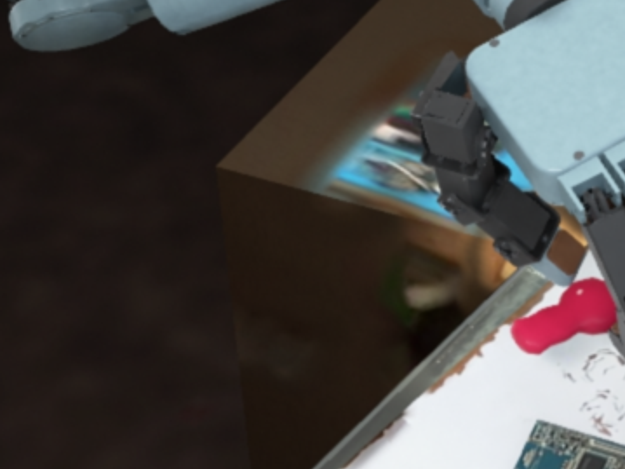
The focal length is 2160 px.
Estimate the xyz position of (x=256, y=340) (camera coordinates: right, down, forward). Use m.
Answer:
(-0.054, 0.102, 2.091)

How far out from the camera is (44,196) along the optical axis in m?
2.969

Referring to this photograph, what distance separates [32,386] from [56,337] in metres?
0.087

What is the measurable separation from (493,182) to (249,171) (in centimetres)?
87.1

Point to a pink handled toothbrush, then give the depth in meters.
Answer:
(584, 312), 1.078 meters

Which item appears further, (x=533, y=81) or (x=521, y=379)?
(x=521, y=379)

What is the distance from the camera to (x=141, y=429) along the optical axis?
103.92 inches

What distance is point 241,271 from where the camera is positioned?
2034 mm

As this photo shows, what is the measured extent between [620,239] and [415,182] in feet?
3.032

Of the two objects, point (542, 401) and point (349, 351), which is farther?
point (349, 351)

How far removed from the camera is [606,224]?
39.35 inches

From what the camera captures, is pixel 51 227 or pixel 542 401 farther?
pixel 51 227

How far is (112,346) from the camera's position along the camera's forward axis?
2.748m

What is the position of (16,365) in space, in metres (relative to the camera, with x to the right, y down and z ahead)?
(-0.372, 0.164, 2.733)

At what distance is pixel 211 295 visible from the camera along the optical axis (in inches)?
110.44

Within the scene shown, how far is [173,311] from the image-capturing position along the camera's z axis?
278.8cm

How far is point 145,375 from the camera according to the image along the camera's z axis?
2706mm

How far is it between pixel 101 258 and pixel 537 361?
1.784 metres
